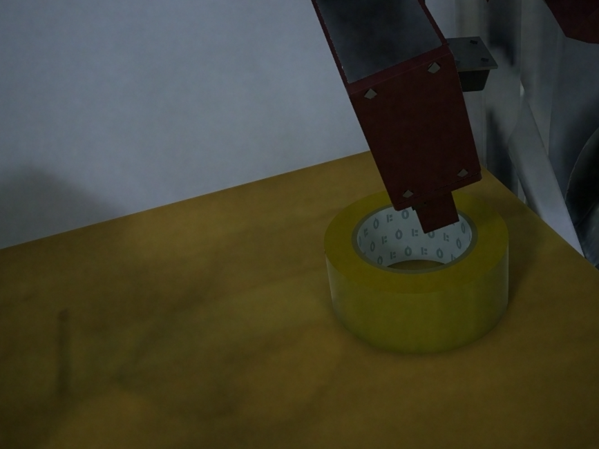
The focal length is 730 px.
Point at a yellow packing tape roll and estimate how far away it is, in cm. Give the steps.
Position in the image: (476, 304)
Endpoints: (328, 272), (508, 272)
Apparent size = 508 - 328 = 180 px
True size ~ 11.5 cm
Distance from the camera = focal length * true size / apparent size = 730 * 11.5 / 180 = 46.6 cm
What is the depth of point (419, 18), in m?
0.304
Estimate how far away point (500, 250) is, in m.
0.466
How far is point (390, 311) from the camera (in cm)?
45.8
